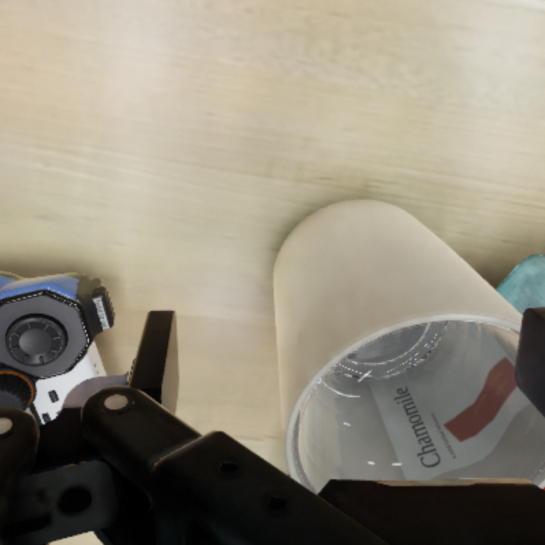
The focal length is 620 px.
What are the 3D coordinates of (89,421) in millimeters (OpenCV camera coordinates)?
(-31, 25, 104)

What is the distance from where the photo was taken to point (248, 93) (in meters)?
0.272

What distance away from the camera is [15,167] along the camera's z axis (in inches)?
10.88

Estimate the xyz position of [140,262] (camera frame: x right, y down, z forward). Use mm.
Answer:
(-66, -5, 307)

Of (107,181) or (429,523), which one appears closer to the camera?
(429,523)

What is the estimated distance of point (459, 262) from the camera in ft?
0.796

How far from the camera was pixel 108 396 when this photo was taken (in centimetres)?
10.9

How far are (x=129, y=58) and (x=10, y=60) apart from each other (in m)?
0.051

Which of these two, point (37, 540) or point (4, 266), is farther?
point (4, 266)

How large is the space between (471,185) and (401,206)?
1.35 inches

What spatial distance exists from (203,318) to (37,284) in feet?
0.297

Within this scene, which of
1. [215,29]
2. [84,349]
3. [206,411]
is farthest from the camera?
[206,411]

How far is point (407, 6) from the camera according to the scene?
0.860 ft

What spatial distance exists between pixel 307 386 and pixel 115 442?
11.0cm

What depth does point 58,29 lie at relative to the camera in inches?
9.83

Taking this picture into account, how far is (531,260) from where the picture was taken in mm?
297

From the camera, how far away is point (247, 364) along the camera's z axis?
0.344 meters
